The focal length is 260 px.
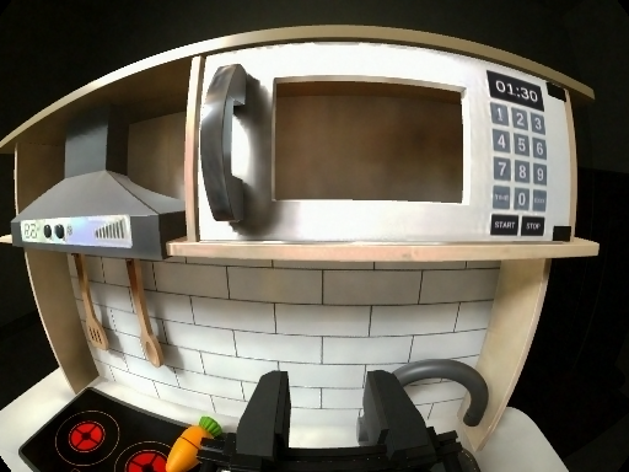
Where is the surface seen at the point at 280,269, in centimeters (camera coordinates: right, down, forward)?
(-3.3, 3.3, 25.5)

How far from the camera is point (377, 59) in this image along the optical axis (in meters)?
0.13

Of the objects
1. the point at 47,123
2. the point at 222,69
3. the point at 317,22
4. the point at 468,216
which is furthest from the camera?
the point at 317,22

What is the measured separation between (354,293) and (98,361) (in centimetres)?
43.9

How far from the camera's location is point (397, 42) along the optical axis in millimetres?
127

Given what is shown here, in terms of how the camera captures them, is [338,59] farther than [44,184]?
No

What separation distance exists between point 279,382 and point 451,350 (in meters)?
0.24

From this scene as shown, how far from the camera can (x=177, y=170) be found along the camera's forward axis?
256 millimetres

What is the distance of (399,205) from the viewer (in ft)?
0.47

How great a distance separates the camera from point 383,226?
14.7 cm

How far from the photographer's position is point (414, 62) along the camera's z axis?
0.13m

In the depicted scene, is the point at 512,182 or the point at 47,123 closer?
the point at 512,182

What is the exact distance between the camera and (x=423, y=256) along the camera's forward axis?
0.472ft

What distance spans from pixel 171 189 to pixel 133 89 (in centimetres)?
12.2

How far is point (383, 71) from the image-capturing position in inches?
5.22

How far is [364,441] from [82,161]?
431mm

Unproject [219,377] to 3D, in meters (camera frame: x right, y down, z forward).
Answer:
(-0.120, 0.178, 0.284)
